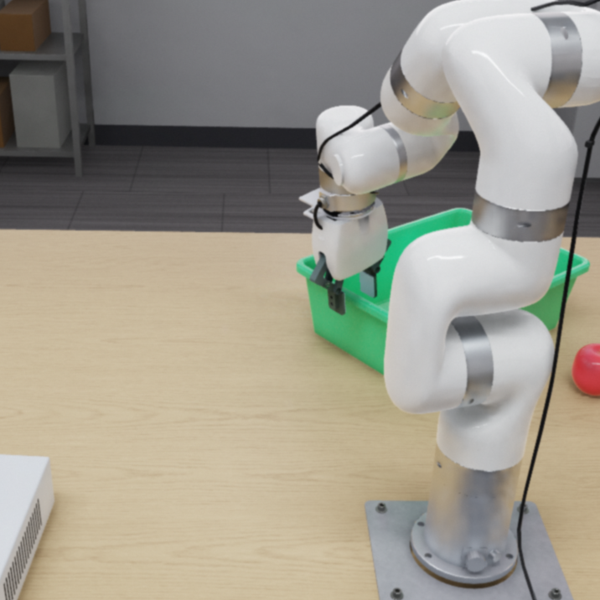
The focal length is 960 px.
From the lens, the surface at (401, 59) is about one thousand forty-six millimetres away.
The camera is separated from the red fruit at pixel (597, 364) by one thousand four hundred twenty-one millimetres.
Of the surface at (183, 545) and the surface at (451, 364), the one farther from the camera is the surface at (183, 545).
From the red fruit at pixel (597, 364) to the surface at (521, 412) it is four hundred seventy-one millimetres.
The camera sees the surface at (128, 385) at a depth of one thousand four hundred thirty-four millimetres.
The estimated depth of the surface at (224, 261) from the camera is one thousand eight hundred twenty-eight millimetres.
